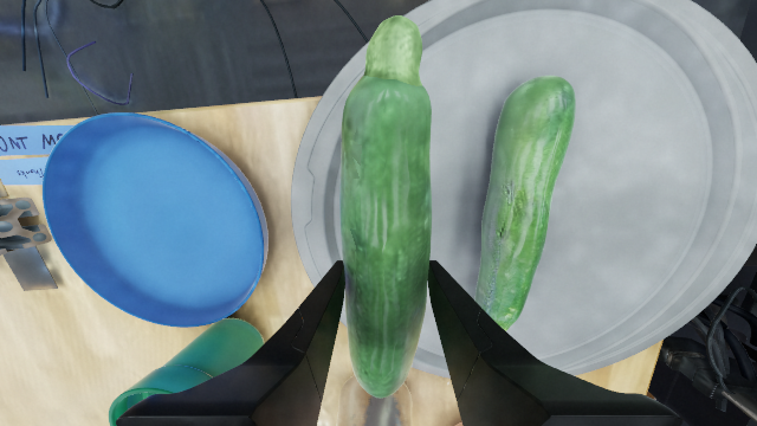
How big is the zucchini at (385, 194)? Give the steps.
Physical size ≈ 17.1 cm
Edge pixels: (385, 20), (385, 397)
Size in pixels = 397 - 20 = 377 px
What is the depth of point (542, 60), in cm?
15.4
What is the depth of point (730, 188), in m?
0.162
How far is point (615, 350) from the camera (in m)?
0.202
